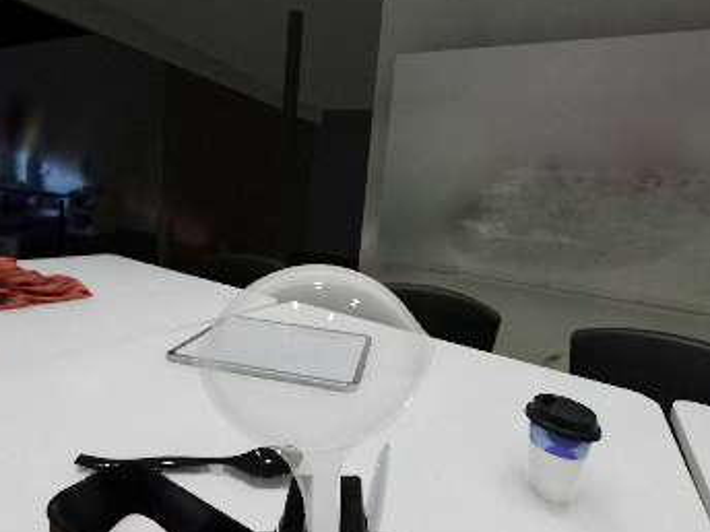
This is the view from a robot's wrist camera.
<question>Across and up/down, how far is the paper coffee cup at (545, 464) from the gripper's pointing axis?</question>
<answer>right 236mm; down 155mm</answer>
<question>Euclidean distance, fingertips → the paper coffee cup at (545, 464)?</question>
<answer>430mm</answer>
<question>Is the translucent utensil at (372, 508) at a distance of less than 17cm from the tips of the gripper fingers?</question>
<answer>yes</answer>
